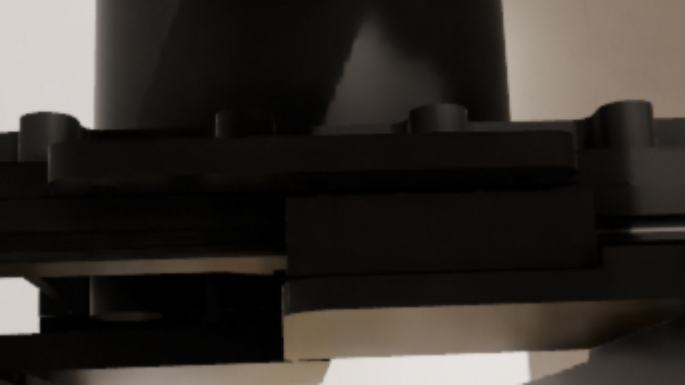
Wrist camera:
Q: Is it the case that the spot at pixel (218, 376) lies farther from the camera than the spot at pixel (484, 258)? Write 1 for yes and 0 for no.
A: 1
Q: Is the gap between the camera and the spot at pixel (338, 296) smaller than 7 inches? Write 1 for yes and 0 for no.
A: 1
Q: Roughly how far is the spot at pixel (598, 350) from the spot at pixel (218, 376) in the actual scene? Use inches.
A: 2.2 inches.
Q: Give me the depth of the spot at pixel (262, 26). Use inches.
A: 5.2 inches.
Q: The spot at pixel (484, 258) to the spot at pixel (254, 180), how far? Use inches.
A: 0.9 inches.
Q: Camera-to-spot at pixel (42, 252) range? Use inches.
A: 4.3 inches.
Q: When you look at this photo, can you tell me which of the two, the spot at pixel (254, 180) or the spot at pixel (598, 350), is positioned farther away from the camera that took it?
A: The spot at pixel (598, 350).
